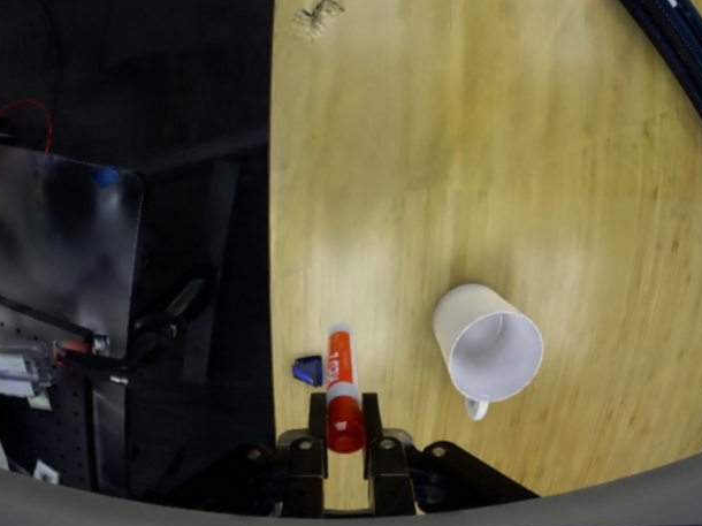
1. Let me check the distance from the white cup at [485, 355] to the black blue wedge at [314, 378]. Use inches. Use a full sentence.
The distance from the white cup at [485, 355] to the black blue wedge at [314, 378] is 6.0 in.
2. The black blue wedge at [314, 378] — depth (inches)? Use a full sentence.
The black blue wedge at [314, 378] sits 14.8 in from the camera.
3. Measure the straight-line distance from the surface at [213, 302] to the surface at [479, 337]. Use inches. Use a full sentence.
The real-world distance between the surface at [213, 302] and the surface at [479, 337] is approximately 33.0 in.
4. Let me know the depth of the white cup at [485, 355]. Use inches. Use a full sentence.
The photo places the white cup at [485, 355] at a depth of 14.3 in.
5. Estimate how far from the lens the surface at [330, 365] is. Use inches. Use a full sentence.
Relative to the camera, the surface at [330, 365] sits at a depth of 8.9 in.
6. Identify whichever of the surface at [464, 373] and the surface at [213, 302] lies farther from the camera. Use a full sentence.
Between the surface at [464, 373] and the surface at [213, 302], the object deeper in the scene is the surface at [213, 302].
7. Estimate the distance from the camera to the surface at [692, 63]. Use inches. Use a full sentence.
In this image, the depth of the surface at [692, 63] is roughly 11.2 in.
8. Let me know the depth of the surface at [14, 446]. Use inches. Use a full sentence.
From where the picture was taken, the surface at [14, 446] is about 15.2 in away.
